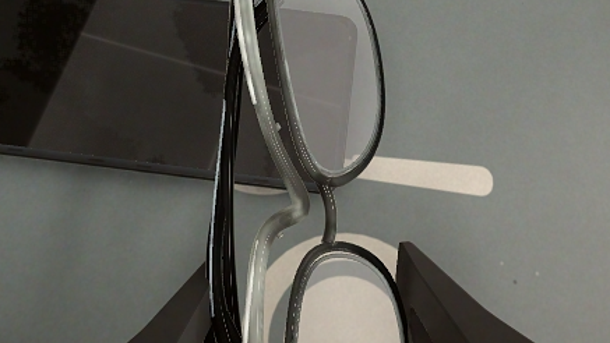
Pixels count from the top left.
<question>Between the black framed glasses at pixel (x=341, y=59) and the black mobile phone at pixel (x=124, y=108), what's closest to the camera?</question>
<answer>the black framed glasses</answer>
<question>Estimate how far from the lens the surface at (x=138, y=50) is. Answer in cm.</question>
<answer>17.9 centimetres</answer>
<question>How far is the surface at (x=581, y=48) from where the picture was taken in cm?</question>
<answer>18.9 centimetres</answer>
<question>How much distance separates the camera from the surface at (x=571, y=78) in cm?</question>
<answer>18.7 centimetres</answer>
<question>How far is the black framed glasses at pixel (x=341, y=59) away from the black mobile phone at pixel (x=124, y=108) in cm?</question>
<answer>10.4 centimetres</answer>
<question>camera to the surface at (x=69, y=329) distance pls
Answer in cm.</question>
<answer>16.9 centimetres</answer>
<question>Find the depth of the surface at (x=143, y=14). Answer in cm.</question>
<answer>18.2 centimetres</answer>
